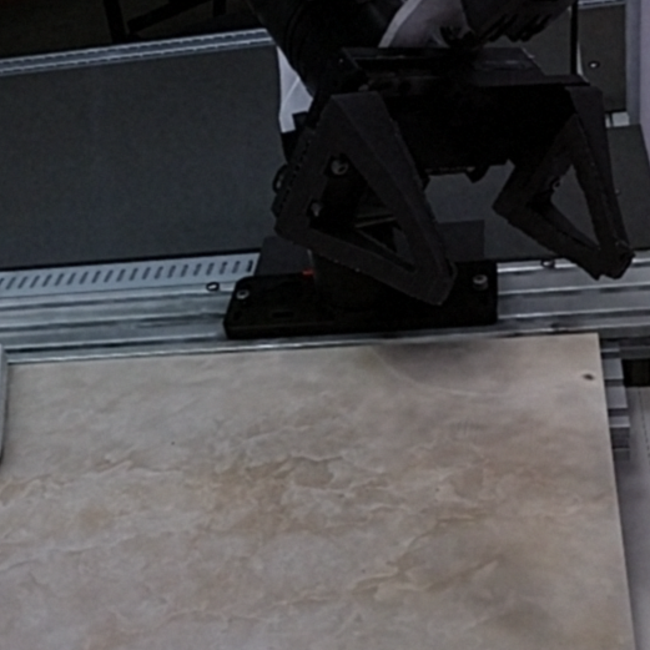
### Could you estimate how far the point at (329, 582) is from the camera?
0.623 meters.

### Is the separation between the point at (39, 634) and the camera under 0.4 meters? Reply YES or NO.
NO

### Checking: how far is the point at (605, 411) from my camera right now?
Roughly 0.702 meters.

